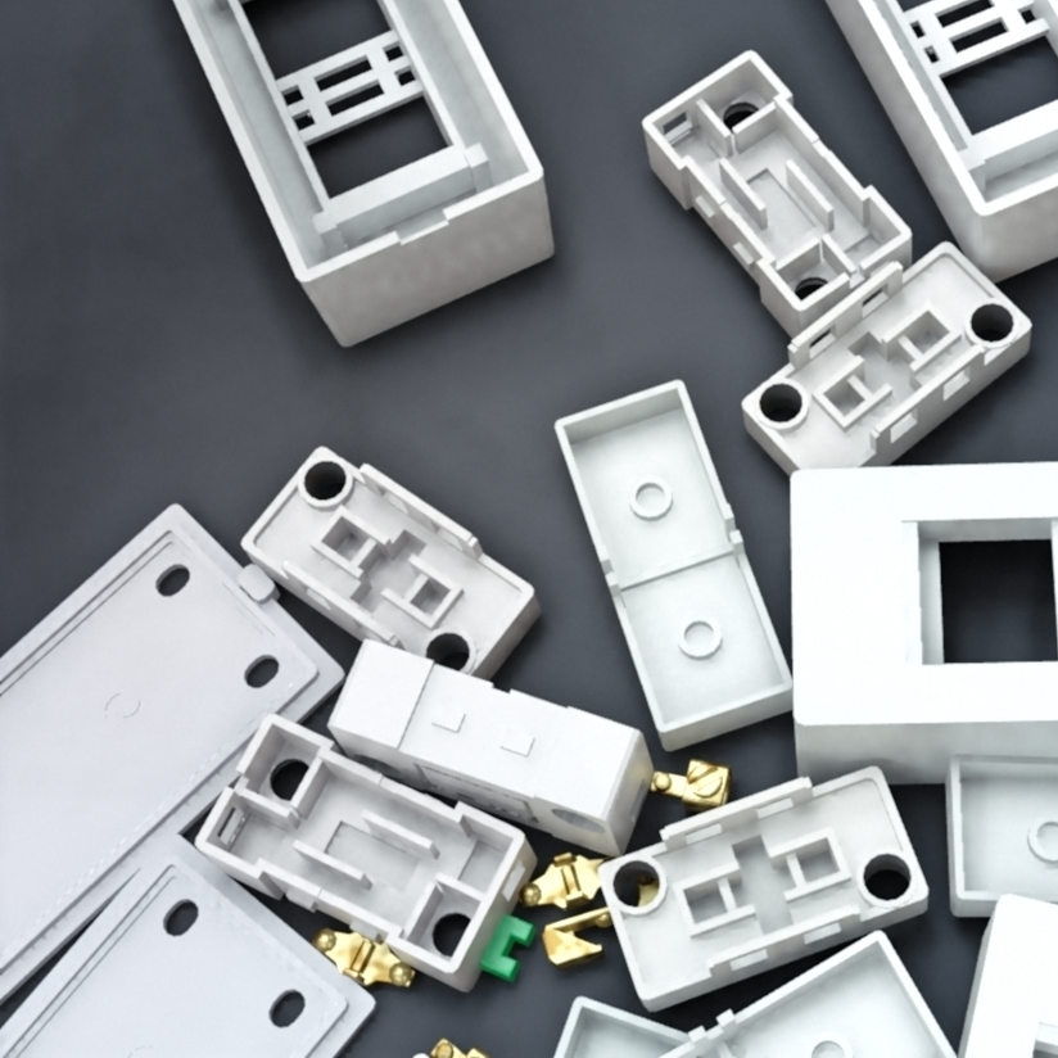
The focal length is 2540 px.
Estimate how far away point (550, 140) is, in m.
0.373
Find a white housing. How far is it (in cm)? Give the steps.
Pixel: (485, 176)
Edge pixels: (222, 108), (458, 3)
Apparent span = sqrt((458 - 222)^2 + (108 - 3)^2) = 258 px
True span ≈ 3.6 cm
Distance from the camera = focal length * true span / apparent span = 2540 * 3.6 / 258 = 35.4 cm
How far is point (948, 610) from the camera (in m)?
0.337
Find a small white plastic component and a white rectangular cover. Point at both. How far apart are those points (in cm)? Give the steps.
Small white plastic component: at (806, 891), depth ≈ 31.0 cm
White rectangular cover: at (652, 451), depth ≈ 34.8 cm
Difference in the image plane ≈ 5.6 cm
Depth difference = 34.8 - 31.0 = 3.8 cm
Total distance = sqrt(difference in the image plane^2 + depth difference^2) = sqrt(5.6^2 + 3.8^2) = 6.8 cm
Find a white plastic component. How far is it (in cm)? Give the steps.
Pixel: (912, 333)
Edge pixels: (772, 458), (989, 282)
Apparent span = sqrt((989 - 772)^2 + (458 - 282)^2) = 279 px
True span ≈ 3.9 cm
Distance from the camera = focal length * true span / apparent span = 2540 * 3.9 / 279 = 35.5 cm
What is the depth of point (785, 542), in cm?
34.3
